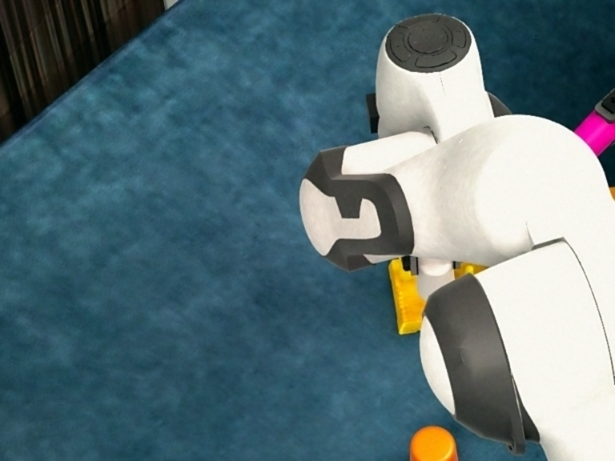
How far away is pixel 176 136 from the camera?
249.1 centimetres

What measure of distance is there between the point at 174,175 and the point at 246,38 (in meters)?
0.178

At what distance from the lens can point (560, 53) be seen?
8.268 ft

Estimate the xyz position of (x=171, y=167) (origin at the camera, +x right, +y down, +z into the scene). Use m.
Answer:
(-0.135, -0.062, 2.473)

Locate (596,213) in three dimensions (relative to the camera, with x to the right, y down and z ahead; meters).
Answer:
(0.190, -0.011, 1.637)

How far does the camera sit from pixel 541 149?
1.642 meters

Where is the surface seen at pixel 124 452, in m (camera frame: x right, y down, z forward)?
(-0.170, 0.206, 2.312)

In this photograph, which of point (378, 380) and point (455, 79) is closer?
point (455, 79)

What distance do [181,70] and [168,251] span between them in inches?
8.45

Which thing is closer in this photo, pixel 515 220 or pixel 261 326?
pixel 515 220

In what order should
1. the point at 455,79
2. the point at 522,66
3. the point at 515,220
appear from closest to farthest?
the point at 515,220 < the point at 455,79 < the point at 522,66

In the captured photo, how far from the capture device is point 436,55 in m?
1.968

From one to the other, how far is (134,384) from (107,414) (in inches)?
1.54

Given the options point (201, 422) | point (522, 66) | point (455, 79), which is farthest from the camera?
point (522, 66)

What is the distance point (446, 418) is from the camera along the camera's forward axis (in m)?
2.311

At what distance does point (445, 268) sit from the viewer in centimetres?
226.1

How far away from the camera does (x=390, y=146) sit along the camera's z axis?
197.0 cm

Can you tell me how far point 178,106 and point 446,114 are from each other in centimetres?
59.8

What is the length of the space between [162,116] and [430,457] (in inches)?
19.36

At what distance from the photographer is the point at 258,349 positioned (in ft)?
7.743

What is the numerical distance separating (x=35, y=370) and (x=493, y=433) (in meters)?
0.853

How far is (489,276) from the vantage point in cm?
160.3

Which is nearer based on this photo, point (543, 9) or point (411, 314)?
point (411, 314)
